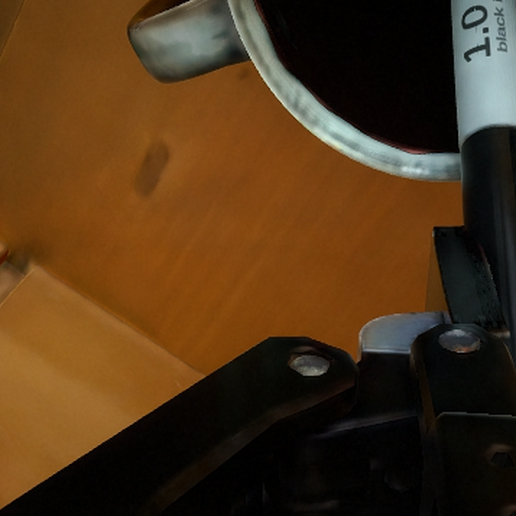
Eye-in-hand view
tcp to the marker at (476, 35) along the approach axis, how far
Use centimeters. Approximately 2.4 cm
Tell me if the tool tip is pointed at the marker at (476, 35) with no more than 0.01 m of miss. No
